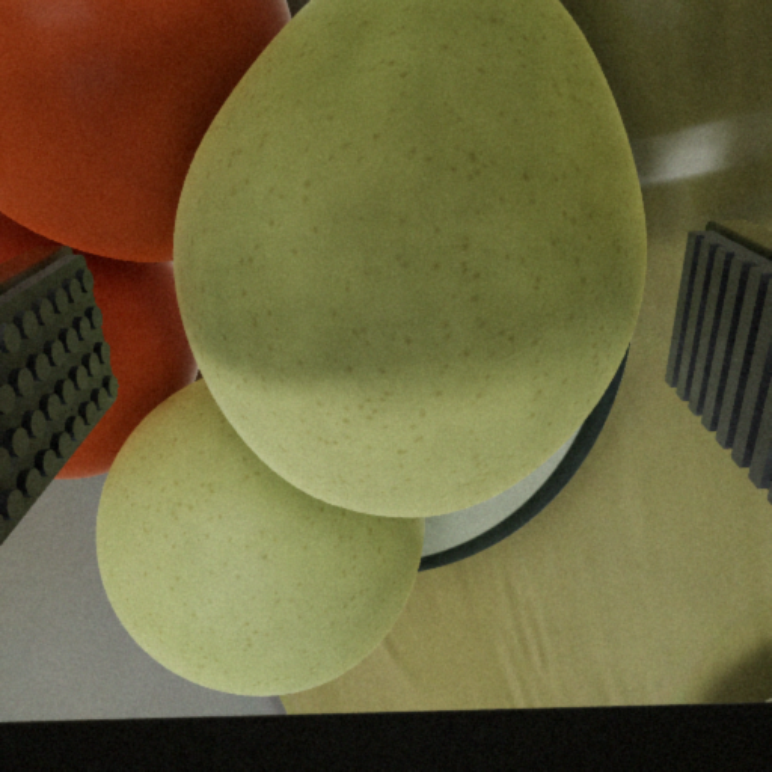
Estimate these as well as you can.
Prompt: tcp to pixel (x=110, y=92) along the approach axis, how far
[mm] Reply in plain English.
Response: In the gripper's forward direction, the gap from the tips to pixel (x=110, y=92) measures 14 millimeters.

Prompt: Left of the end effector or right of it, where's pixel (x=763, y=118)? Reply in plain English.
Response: With the gripper as reference, pixel (x=763, y=118) sits to the right.

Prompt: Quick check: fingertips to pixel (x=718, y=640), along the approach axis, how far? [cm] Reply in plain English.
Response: The along-axis distance from the fingertips to pixel (x=718, y=640) works out to 3.1 centimeters.

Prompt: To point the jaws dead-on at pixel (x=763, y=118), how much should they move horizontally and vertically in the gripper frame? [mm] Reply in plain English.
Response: To center pixel (x=763, y=118) on the tool axis, the gripper moves 68 millimeters right and 23 millimeters up.

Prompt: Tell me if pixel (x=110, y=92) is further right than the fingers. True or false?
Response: False.

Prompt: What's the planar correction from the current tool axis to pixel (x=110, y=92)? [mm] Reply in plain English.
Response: In the tool frame, pointing the fingers straight at pixel (x=110, y=92) calls for a shift of 43 millimeters left and 28 millimeters up.

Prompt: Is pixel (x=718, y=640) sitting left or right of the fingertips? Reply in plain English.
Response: The lateral correction needed for pixel (x=718, y=640) is to the right.

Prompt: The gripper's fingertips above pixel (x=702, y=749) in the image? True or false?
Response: True.

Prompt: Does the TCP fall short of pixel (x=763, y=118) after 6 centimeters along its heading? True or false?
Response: False.

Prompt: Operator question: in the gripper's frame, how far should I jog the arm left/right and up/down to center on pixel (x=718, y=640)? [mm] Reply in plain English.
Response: Aligning the claw with pixel (x=718, y=640) in the gripper's own frame takes 87 millimeters right and 106 millimeters down.

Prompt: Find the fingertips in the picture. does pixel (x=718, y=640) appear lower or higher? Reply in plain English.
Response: Pixel (x=718, y=640) is lower in the picture.

